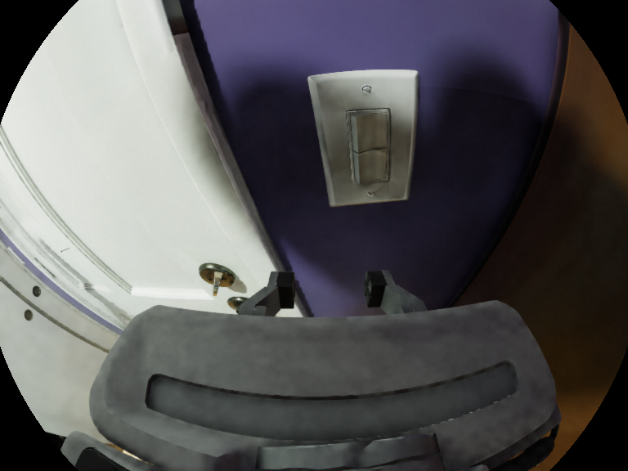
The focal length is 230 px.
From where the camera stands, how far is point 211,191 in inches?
7.51

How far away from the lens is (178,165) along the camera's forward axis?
0.187m

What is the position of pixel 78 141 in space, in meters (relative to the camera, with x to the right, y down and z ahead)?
(-0.292, -0.116, 0.159)

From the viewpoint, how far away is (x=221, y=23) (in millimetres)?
99

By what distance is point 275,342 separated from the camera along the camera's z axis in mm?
81

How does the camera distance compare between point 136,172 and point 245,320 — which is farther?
point 136,172

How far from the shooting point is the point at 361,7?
93 millimetres

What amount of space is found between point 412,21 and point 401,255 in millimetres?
264

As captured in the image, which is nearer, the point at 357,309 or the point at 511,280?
the point at 511,280

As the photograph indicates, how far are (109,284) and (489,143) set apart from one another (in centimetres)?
76.9

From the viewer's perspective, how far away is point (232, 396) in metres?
0.061

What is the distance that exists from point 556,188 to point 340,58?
0.221 metres

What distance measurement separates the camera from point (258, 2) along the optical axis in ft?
0.295

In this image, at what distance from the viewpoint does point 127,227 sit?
0.279m

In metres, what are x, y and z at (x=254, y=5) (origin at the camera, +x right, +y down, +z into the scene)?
(-0.039, -0.150, 0.092)

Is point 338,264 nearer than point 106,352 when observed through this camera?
Yes

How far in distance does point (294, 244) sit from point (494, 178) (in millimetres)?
245
